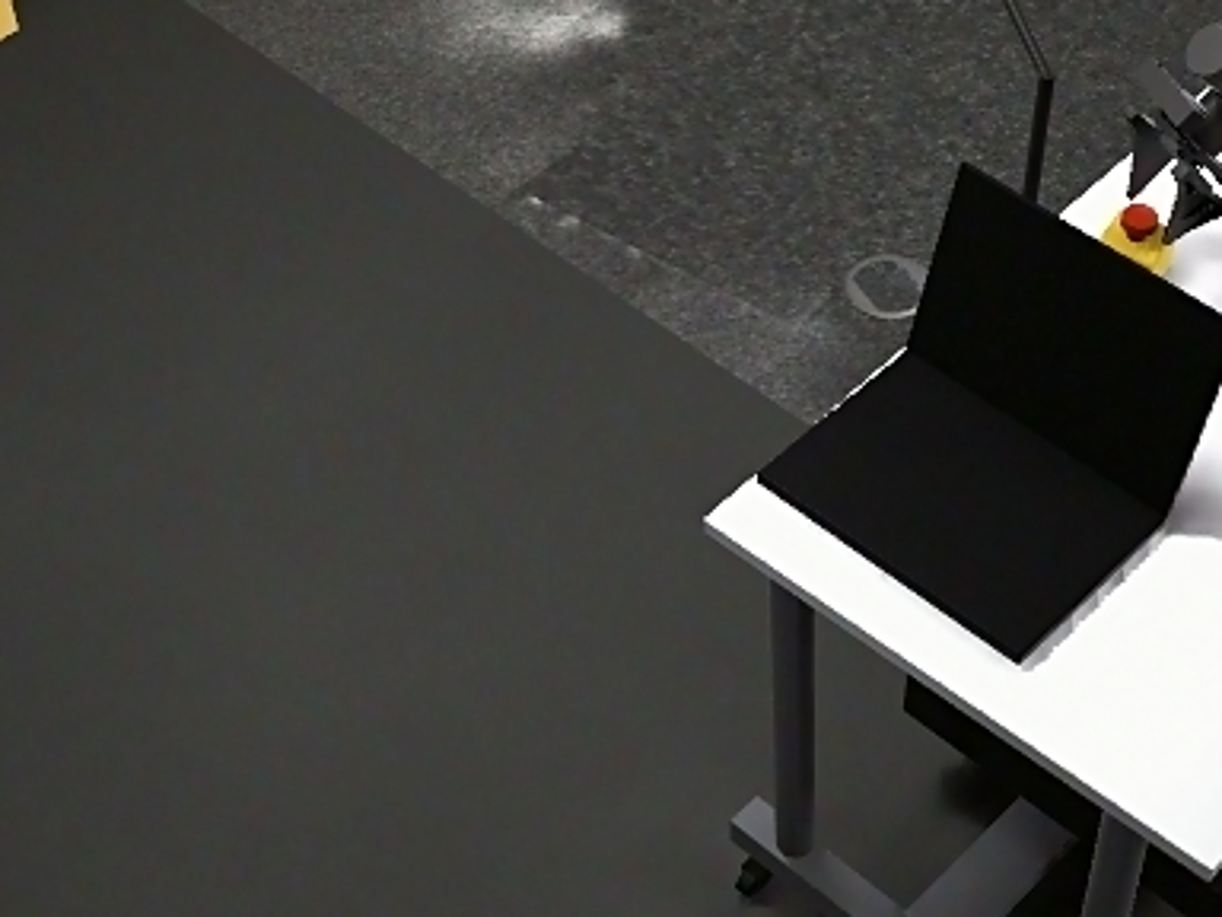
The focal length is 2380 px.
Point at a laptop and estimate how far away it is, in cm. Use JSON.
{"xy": [962, 460], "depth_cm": 240.9}
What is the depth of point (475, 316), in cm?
360.0
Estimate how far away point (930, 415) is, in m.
2.448
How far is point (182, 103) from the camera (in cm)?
390.1
